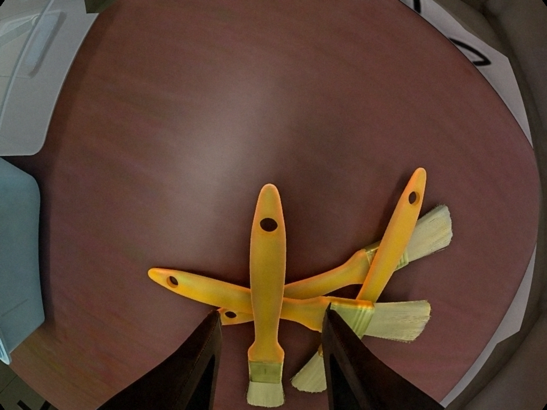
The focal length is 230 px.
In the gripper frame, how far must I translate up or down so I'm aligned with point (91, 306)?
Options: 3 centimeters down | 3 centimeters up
3 centimeters down
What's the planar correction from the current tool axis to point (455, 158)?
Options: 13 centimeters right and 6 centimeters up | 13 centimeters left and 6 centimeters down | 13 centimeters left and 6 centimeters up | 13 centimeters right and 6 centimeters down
13 centimeters right and 6 centimeters up
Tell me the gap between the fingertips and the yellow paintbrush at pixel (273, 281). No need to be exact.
2 centimeters.
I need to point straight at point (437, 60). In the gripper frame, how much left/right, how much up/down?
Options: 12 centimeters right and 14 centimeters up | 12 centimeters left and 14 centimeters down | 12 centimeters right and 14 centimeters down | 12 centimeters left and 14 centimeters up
12 centimeters right and 14 centimeters up
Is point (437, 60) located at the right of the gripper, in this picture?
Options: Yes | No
Yes
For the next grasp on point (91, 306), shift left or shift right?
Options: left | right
left
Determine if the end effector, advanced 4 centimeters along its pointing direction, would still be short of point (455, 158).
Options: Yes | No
Yes
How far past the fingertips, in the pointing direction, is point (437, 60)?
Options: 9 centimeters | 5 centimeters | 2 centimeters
9 centimeters
